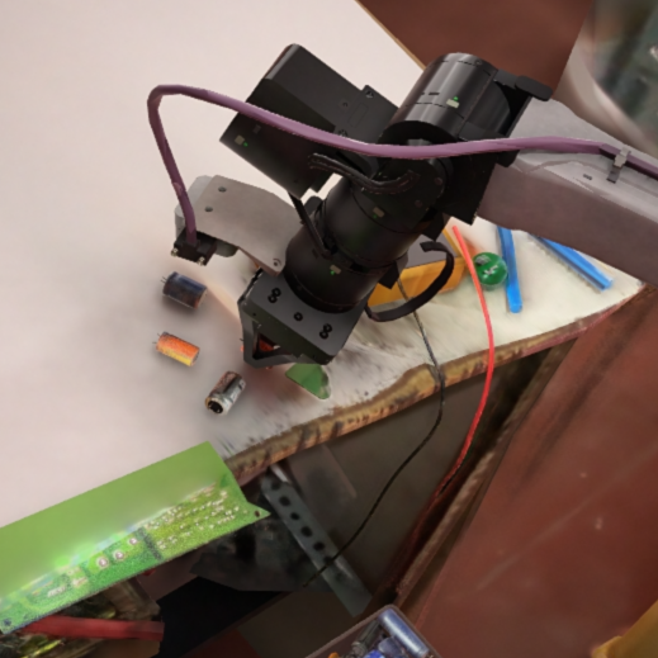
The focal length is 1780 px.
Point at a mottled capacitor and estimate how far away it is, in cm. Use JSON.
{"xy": [223, 388], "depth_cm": 114.1}
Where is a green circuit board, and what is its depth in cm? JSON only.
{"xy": [118, 516], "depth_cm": 108.4}
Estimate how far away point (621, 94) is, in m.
2.319
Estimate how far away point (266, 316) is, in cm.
106.7
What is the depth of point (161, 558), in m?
1.072
